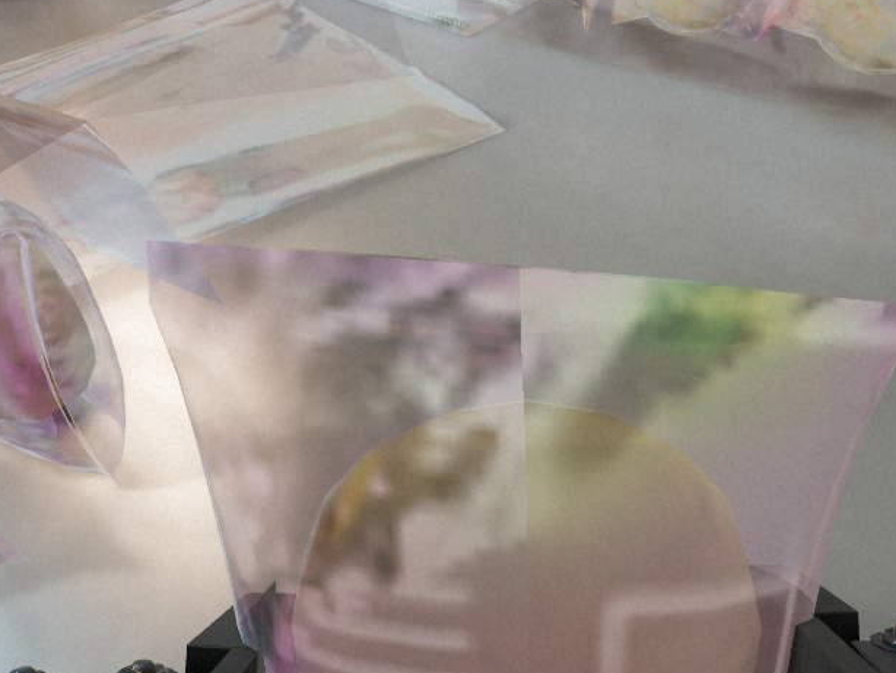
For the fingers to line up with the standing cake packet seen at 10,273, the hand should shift 3.9 in left.
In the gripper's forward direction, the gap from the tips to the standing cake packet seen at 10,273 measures 2.3 in.
